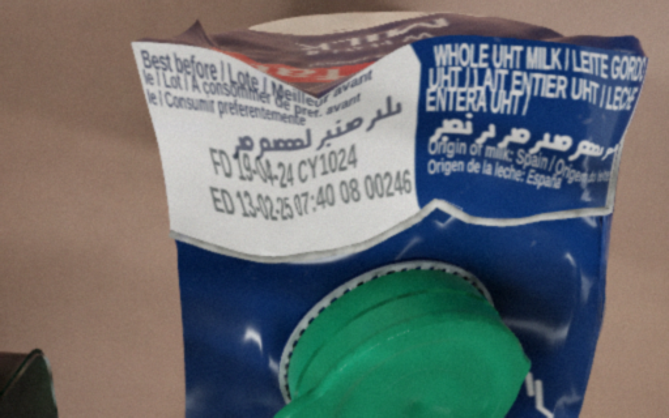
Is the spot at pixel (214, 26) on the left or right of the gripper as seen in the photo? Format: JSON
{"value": "left"}
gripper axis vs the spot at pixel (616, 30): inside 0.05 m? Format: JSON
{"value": false}
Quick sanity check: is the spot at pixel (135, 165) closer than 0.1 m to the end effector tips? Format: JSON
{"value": false}
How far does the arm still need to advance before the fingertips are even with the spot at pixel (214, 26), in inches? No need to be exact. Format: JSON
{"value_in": 8}
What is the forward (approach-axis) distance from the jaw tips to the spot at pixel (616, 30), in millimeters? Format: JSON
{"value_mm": 194}
